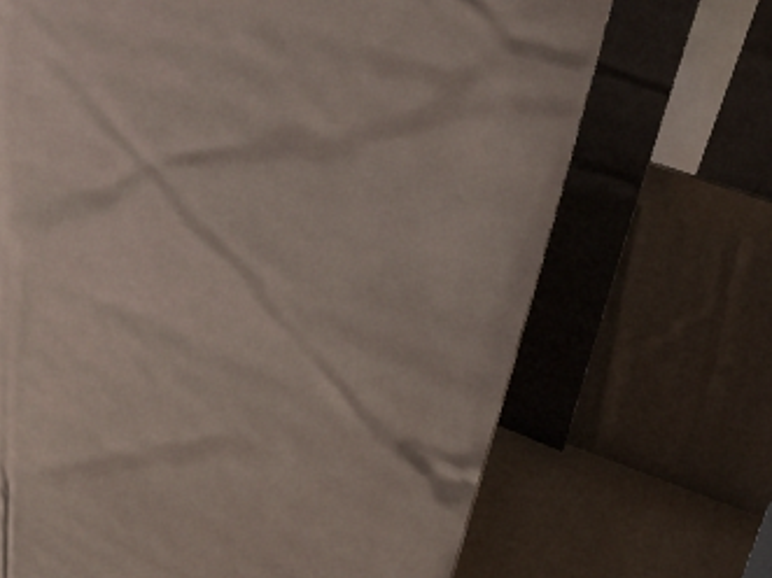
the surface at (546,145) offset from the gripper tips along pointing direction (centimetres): 8.2
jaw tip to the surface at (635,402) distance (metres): 0.280
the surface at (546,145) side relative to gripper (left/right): right
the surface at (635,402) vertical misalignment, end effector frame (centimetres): 15.0 down
